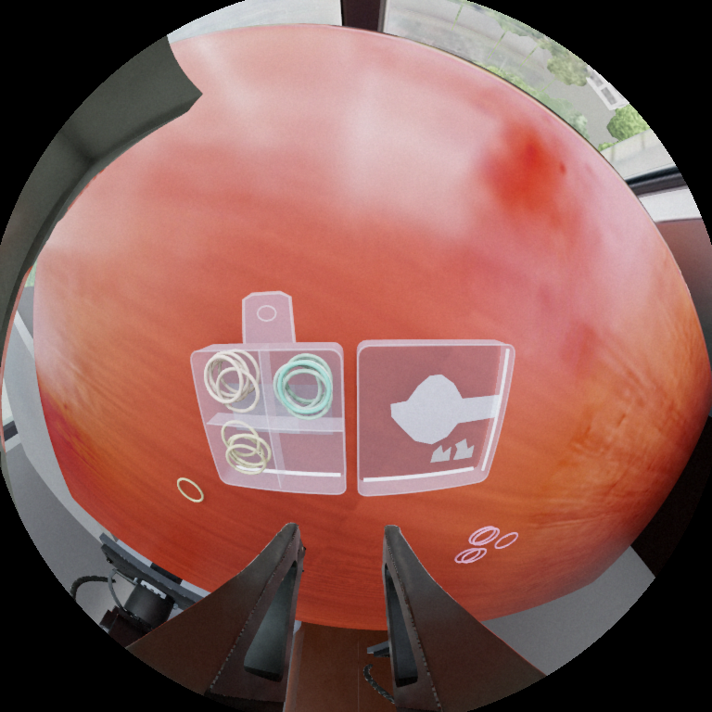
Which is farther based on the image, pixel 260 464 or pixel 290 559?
pixel 260 464

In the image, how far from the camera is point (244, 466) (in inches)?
4.43

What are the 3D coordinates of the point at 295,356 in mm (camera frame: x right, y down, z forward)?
(-23, 0, 97)

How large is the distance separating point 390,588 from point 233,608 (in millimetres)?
53

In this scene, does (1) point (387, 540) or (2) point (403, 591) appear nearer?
(2) point (403, 591)

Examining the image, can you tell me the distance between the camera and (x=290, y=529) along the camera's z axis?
72mm

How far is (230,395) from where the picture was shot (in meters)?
0.099

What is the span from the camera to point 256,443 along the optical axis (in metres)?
0.109

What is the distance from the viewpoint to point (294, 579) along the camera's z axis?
0.062 meters

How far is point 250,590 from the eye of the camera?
0.129ft

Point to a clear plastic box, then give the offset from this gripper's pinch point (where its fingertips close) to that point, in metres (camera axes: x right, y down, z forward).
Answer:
[416, 424], offset (0.032, -0.037, 0.028)

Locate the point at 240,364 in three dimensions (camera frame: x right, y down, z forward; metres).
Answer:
(-0.047, 0.004, 0.098)

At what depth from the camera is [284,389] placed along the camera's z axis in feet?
0.304

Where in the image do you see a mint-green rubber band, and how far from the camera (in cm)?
(315, 411), 9.3 cm

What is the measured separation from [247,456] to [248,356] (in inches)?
1.96

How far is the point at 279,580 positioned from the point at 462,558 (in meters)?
0.159

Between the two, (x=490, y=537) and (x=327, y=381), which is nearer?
(x=327, y=381)

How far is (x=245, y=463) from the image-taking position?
0.109m

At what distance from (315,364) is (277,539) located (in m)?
0.062
